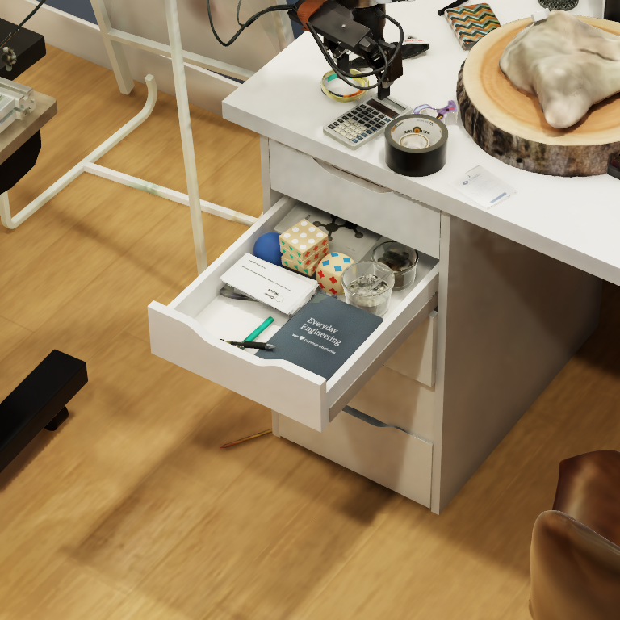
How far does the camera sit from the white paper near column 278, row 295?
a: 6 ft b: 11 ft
b
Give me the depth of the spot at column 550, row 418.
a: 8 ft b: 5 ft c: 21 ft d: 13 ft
d
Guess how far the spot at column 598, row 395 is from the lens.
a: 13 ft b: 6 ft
a
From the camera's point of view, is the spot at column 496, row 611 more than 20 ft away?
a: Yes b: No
b
